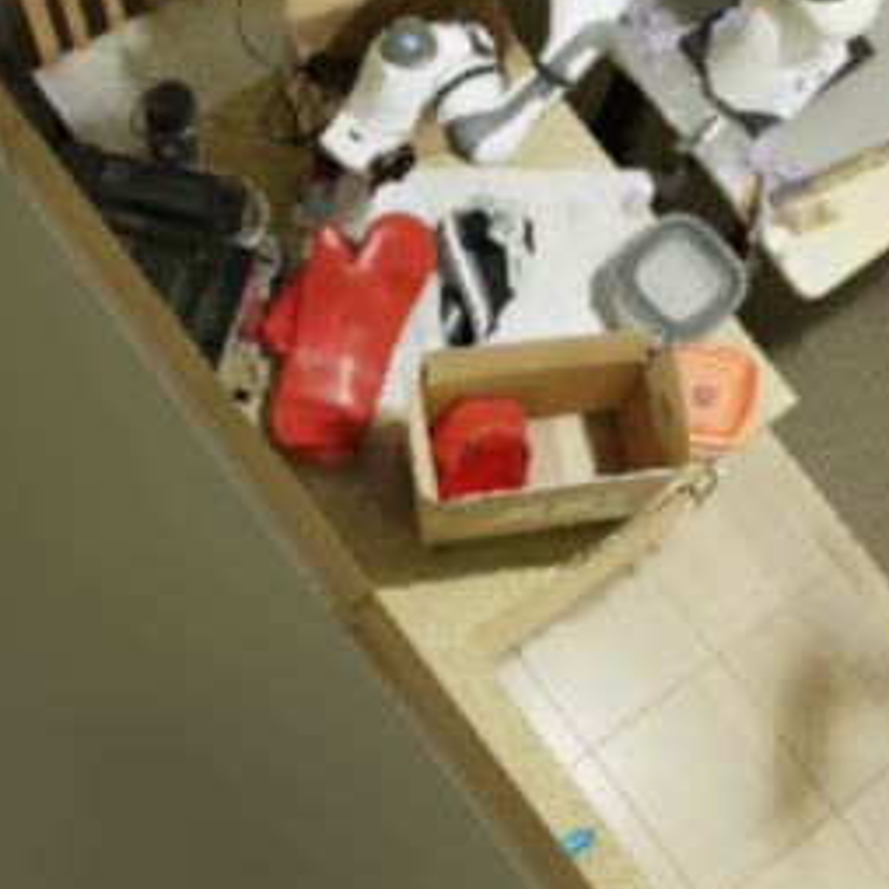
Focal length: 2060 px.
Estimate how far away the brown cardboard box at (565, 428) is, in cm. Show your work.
True span: about 36.7 cm
Opposite edges: (406, 450), (685, 412)
Apparent span = sqrt((685 - 406)^2 + (450 - 412)^2) = 282 px
Depth = focal length * true span / apparent span = 2060 * 36.7 / 282 = 268.1 cm
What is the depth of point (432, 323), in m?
2.963
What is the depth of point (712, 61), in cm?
302.8
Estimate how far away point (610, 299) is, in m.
3.018
